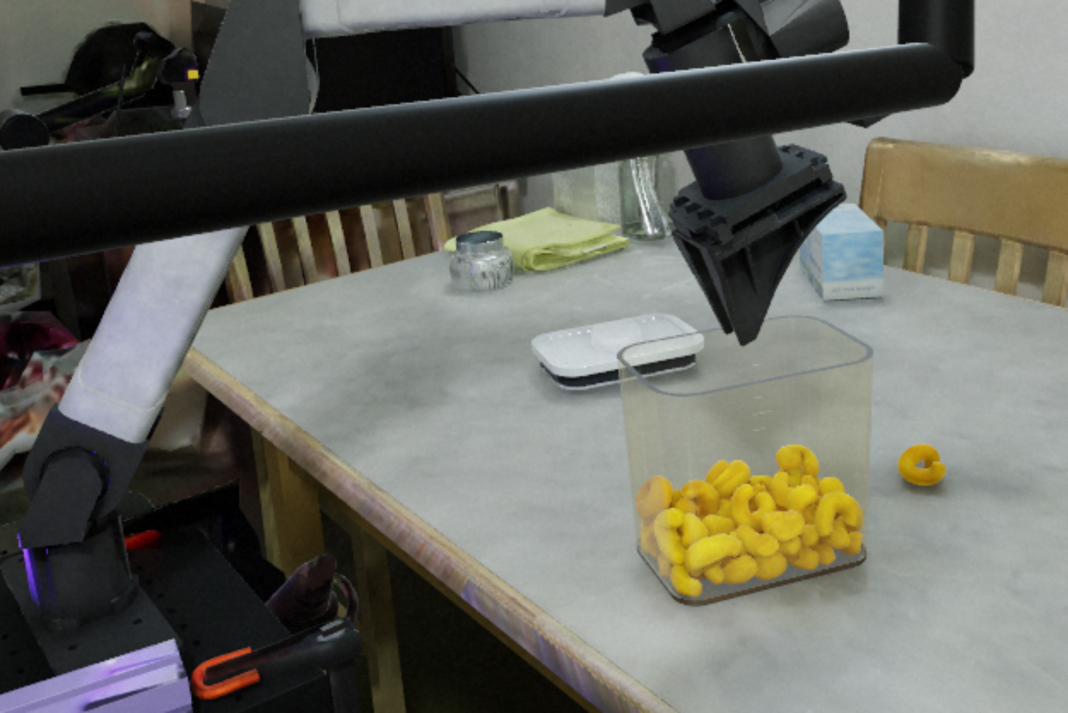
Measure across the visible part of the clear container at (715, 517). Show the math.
Real span ≈ 16.0 cm
Edge pixels: (628, 472), (869, 448)
Apparent span = √((869 − 628)² + (472 − 448)²) = 242 px
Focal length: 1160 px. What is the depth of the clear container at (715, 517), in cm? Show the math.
Depth = focal length × real span ÷ apparent span = 1160 × 16.0 ÷ 242 = 76.7 cm
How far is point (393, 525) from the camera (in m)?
0.92
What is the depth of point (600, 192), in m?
1.66
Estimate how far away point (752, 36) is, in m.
0.72
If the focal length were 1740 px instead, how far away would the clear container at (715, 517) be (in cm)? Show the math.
Depth = focal length × real span ÷ apparent span = 1740 × 16.0 ÷ 242 = 115.0 cm
